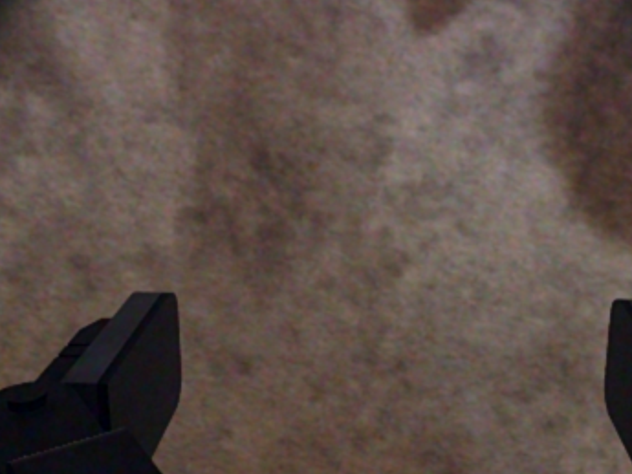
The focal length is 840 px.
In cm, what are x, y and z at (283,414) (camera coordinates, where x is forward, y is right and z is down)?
(33.6, -1.3, 7.0)

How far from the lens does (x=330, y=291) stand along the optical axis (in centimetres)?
31.8

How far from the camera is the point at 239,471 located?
34.6cm

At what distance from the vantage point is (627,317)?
0.449ft

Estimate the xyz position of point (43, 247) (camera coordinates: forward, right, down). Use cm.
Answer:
(32.3, -10.2, 0.4)

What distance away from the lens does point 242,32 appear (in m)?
0.29

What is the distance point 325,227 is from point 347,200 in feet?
0.04

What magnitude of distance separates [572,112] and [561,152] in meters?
0.01

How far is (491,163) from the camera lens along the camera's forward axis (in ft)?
0.98

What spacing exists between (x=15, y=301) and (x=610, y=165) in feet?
0.75

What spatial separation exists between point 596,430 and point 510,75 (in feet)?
0.47

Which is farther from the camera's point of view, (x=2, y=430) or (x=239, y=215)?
(x=239, y=215)

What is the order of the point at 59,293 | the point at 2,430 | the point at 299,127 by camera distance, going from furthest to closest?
the point at 59,293 → the point at 299,127 → the point at 2,430

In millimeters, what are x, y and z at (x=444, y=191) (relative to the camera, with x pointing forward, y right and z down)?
(303, 47, -17)

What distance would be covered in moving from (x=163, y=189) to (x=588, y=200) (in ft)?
0.51

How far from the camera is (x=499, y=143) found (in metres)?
0.30

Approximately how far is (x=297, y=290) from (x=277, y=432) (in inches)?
2.41

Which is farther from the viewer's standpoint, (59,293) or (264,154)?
(59,293)

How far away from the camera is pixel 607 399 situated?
0.15 m

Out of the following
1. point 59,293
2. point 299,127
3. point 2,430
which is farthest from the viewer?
point 59,293

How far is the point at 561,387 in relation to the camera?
1.059ft

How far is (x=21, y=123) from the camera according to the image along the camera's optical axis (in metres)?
0.31

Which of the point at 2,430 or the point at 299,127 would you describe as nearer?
the point at 2,430
